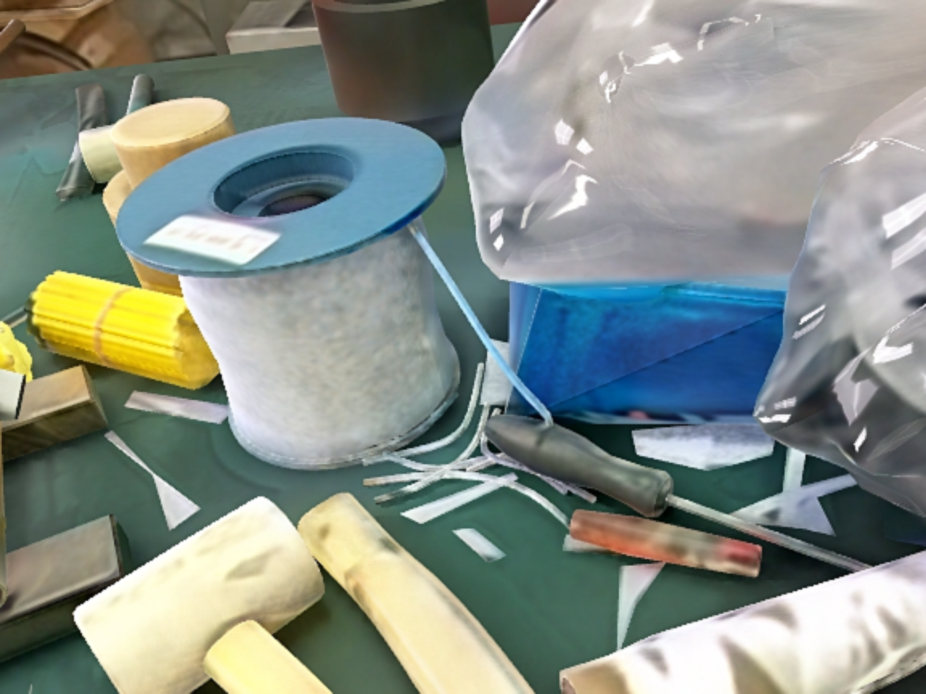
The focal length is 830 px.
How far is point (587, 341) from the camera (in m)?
0.42
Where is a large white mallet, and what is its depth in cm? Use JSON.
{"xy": [232, 601], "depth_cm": 33.0}
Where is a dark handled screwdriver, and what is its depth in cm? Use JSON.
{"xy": [573, 463], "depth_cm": 40.4}
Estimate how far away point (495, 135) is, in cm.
40.9
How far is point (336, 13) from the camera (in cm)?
68.4
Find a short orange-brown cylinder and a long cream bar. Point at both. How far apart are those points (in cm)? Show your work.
Short orange-brown cylinder: pixel (696, 555), depth ≈ 36.4 cm
Long cream bar: pixel (449, 646), depth ≈ 32.2 cm
Gap across the image ≈ 10.6 cm
Depth gap = 36.4 − 32.2 = 4.2 cm
Total distance = √(gap across the image² + depth gap²) = √(10.6² + 4.2²) = 11.4 cm
